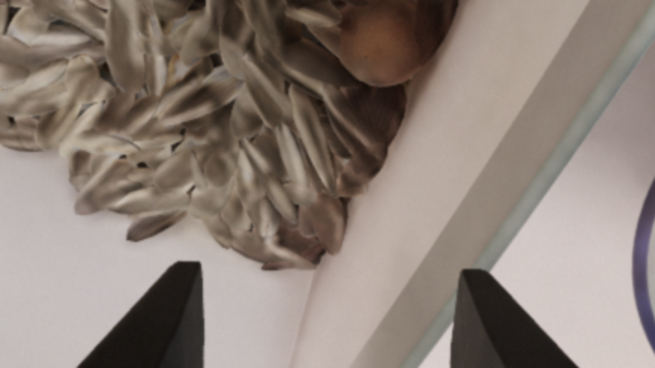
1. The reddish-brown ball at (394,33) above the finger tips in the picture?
Yes
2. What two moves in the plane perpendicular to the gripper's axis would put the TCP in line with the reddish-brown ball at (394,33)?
1.3 centimetres right; 1.4 centimetres down
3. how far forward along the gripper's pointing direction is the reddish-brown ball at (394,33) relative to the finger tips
About 9.4 centimetres
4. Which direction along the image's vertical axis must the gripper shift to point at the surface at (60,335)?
Down
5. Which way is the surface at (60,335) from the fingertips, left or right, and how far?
6.0 centimetres left
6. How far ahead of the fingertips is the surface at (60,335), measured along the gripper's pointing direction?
About 8.0 centimetres
